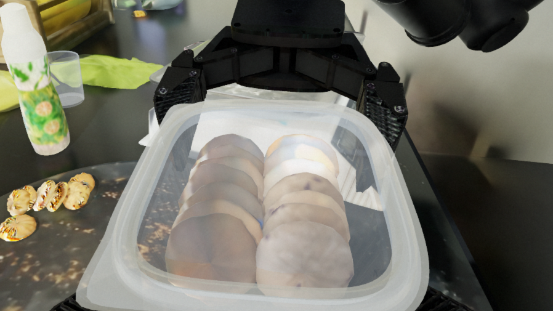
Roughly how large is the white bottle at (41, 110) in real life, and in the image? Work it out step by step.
Actual size ≈ 16.9 cm
Endpoints: (19, 34), (54, 154)
Size in the image = √((54 − 19)² + (154 − 34)²) = 125 px
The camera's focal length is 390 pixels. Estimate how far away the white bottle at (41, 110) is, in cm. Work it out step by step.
Distance = focal length × actual size / size in the image = 390 × 16.9 / 125 = 52.7 cm
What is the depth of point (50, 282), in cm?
38.1
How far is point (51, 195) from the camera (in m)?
0.463
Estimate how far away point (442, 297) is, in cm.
14.1
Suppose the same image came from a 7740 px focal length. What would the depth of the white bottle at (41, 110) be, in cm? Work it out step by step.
Distance = focal length × actual size / size in the image = 7740 × 16.9 / 125 = 1046.4 cm
